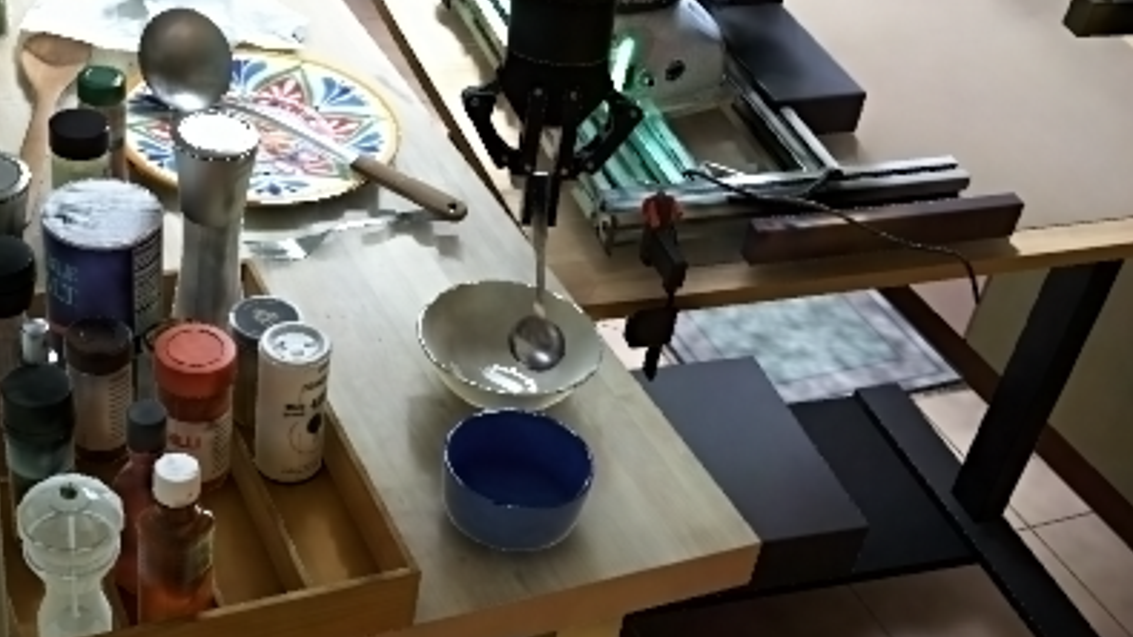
What gripper opening do I need for the blue bowl at (503, 451)?
11 centimeters
Ranking the blue bowl at (503, 451) and the white crumpled towel at (84, 18) by distance from the camera, which comes out farther?
The white crumpled towel
Depth of the metal utensil at (549, 342) from the viewer?
120 centimeters
What depth does the camera see the white shaker canister at (276, 428) at?
117 centimeters
